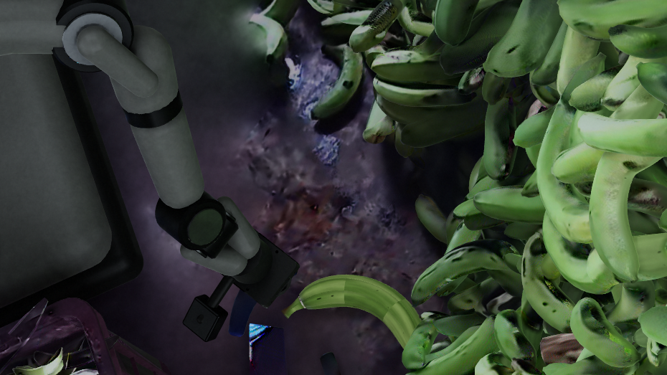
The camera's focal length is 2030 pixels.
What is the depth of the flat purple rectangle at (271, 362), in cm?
263.4
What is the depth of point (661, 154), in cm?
184.1
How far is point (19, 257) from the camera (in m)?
2.462
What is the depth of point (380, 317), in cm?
250.9
